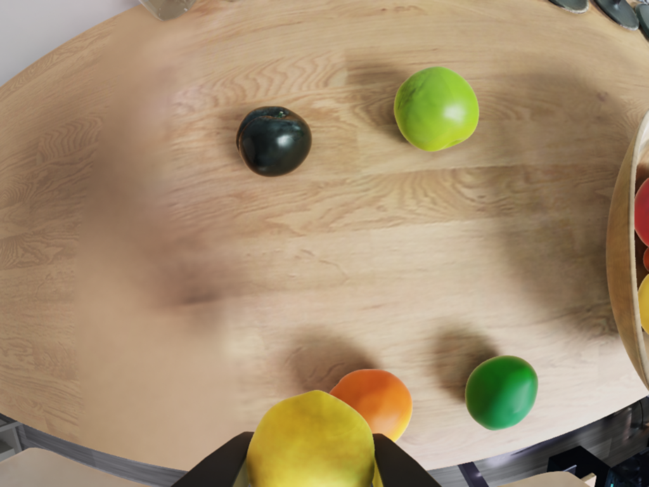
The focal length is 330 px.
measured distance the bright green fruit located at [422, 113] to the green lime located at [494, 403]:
23.7 cm
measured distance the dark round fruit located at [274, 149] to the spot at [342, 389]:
19.5 cm
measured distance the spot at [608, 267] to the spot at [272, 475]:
30.1 cm
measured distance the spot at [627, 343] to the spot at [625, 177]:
13.3 cm
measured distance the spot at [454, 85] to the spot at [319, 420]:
25.2 cm
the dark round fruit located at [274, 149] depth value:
25.4 cm
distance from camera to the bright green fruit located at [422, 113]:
24.0 cm
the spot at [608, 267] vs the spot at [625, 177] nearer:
the spot at [625, 177]
